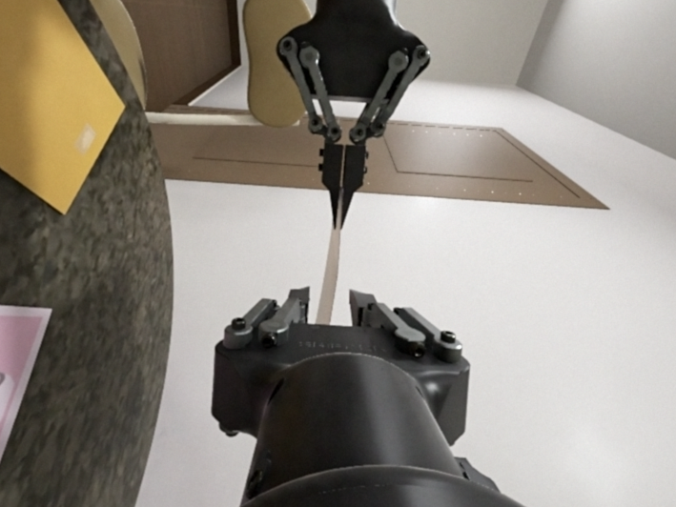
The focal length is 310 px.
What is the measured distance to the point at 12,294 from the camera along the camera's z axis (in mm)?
203

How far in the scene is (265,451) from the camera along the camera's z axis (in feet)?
0.220

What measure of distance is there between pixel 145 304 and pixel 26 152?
23.4 centimetres

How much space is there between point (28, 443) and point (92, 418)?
7.6cm

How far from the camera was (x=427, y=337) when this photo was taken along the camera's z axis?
13.0 cm

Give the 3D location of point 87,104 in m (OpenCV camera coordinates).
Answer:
(-0.217, -0.131, 0.230)

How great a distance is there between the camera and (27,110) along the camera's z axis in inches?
7.16

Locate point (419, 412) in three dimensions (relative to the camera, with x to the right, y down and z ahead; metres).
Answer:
(0.018, 0.034, 0.077)

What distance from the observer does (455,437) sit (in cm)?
11.7

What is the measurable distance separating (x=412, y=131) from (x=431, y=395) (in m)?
1.824

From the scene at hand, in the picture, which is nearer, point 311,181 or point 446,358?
point 446,358

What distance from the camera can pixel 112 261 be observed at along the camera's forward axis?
0.304m

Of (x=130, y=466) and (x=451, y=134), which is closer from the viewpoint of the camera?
(x=130, y=466)

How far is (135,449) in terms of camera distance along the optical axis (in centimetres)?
41.1

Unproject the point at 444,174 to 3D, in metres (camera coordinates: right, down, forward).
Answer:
(0.462, -0.372, 1.337)

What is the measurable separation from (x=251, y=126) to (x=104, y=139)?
1.468 m

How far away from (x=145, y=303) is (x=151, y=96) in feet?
5.469

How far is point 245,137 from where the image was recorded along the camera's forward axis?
1442 mm

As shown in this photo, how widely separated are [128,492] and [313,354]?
0.459 metres

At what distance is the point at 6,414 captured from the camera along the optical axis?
214 millimetres

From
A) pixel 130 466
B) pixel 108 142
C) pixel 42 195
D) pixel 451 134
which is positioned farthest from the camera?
pixel 451 134

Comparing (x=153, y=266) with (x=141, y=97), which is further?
(x=141, y=97)

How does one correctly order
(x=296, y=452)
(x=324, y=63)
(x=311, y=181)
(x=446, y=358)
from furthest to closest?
(x=311, y=181) > (x=324, y=63) > (x=446, y=358) > (x=296, y=452)
